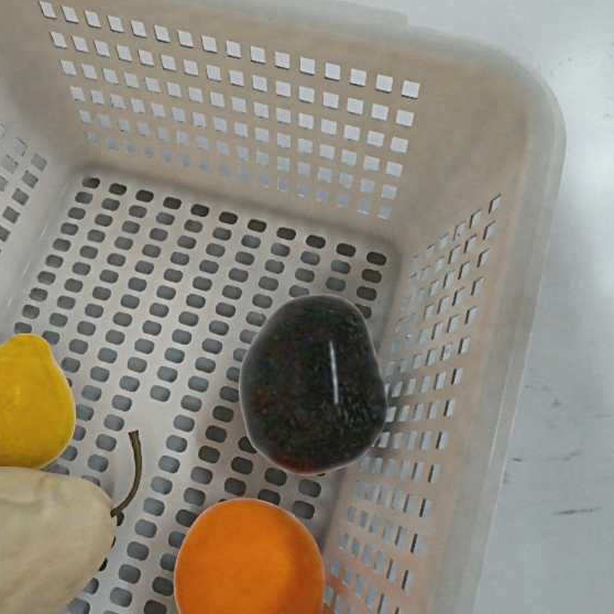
Question: Could you tell me the width of the dark avocado (centimeters)? Number only.
Answer: 5.7

Question: Need depth of the yellow lemon from the camera. Measure in centimeters. Number only.
Answer: 22.7

Question: What is the Euclidean distance between the yellow lemon at 35,408 and the orange fruit at 222,591 (centimeters)? Number only.
Answer: 10.0

Question: What's the depth to the dark avocado (centimeters)? Number only.
Answer: 21.1

